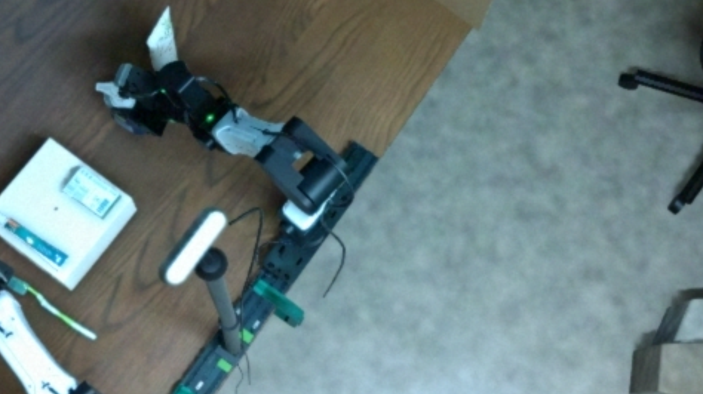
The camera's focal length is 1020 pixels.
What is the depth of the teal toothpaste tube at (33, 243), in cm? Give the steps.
True size ≈ 12.7 cm
Edge pixels: (3, 223), (63, 263)
Apparent size = √((63 − 3)² + (263 − 223)²) = 72 px
Distance from the camera = focal length × true size / apparent size = 1020 × 12.7 / 72 = 179.9 cm
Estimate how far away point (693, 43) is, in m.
2.923
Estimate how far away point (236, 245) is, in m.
1.907
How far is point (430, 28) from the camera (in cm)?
206.2
